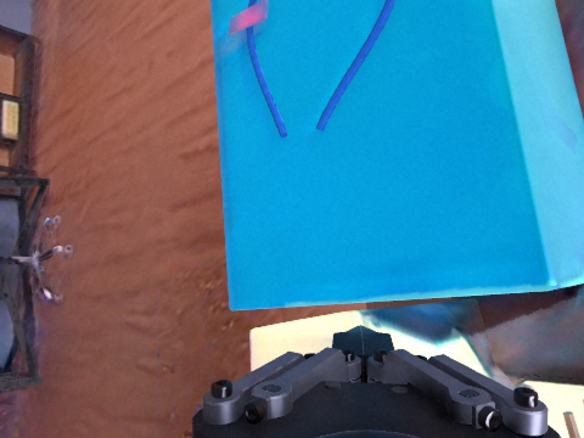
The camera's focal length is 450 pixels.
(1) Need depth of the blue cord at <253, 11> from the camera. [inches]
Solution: about 12.6 inches
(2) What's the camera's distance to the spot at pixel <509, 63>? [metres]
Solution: about 0.199 metres
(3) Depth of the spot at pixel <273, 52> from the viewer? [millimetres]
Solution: about 312 millimetres
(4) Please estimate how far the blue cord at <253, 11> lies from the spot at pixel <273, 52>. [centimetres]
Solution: about 3.7 centimetres
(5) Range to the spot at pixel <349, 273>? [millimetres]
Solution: about 247 millimetres
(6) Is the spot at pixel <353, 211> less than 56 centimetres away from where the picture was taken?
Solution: yes
